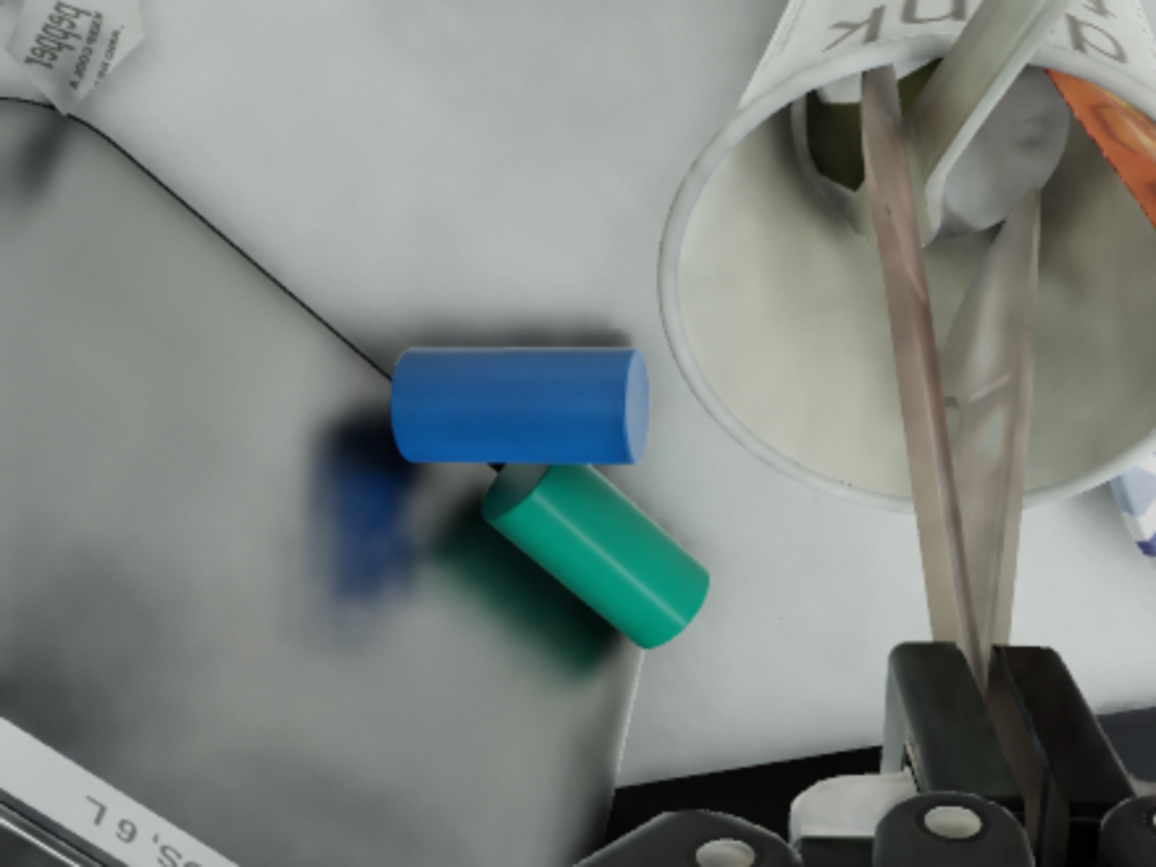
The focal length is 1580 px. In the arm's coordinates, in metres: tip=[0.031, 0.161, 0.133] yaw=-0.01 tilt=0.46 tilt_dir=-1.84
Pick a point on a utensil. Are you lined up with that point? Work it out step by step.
Utensil: at (884, 169)
Going straight down, the gripper lands at: (975, 56)
Offset right in the image ≈ -0.014 m
Offset up in the image ≈ 0.019 m (measured parallel to the ground, though from here the point appears below the landing spot)
Image right, in the arm's axes = (cos(yaw), sin(yaw)) = (cos(-0.01), sin(-0.01)) = (1.000, -0.010)
Image up, in the arm's axes = (-sin(yaw), cos(yaw)) = (0.010, 1.000)
Move = offset right × image right + offset up × image up = -0.014 × (1.000, -0.010) + 0.019 × (0.010, 1.000) = (-0.014, 0.019) m
New position = tip + move = (0.031, 0.161) + (-0.014, 0.019) = (0.017, 0.180) m
Distance to move = √((-0.014)² + 0.019²) = 0.024 m
Lined up (within 0.02 m)? 0.024 ≥ 0.02, so no
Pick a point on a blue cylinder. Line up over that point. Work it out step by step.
Blue cylinder: at (589, 405)
Going straight down, the gripper lands at: (975, 56)
Offset right in the image ≈ -0.076 m
Offset up in the image ≈ -0.112 m
Image right, in the arm's axes = (cos(yaw), sin(yaw)) = (cos(-0.01), sin(-0.01)) = (1.000, -0.010)
Image up, in the arm's axes = (-sin(yaw), cos(yaw)) = (0.010, 1.000)
Move = offset right × image right + offset up × image up = -0.076 × (1.000, -0.010) + (-0.112) × (0.010, 1.000) = (-0.077, -0.111) m
New position = tip + move = (0.031, 0.161) + (-0.077, -0.111) = (-0.046, 0.050) m
Distance to move = √((-0.077)² + (-0.111)²) = 0.135 m
Already lined up (within 0.02 m)? 0.135 ≥ 0.02, so no
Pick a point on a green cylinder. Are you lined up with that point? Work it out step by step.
Green cylinder: at (626, 574)
Going straight down, the gripper lands at: (975, 56)
Offset right in the image ≈ -0.067 m
Offset up in the image ≈ -0.168 m
Image right, in the arm's axes = (cos(yaw), sin(yaw)) = (cos(-0.01), sin(-0.01)) = (1.000, -0.010)
Image up, in the arm's axes = (-sin(yaw), cos(yaw)) = (0.010, 1.000)
Move = offset right × image right + offset up × image up = -0.067 × (1.000, -0.010) + (-0.168) × (0.010, 1.000) = (-0.069, -0.167) m
New position = tip + move = (0.031, 0.161) + (-0.069, -0.167) = (-0.038, -0.006) m
Distance to move = √((-0.069)² + (-0.167)²) = 0.181 m
Lined up (within 0.02 m)? 0.181 ≥ 0.02, so no
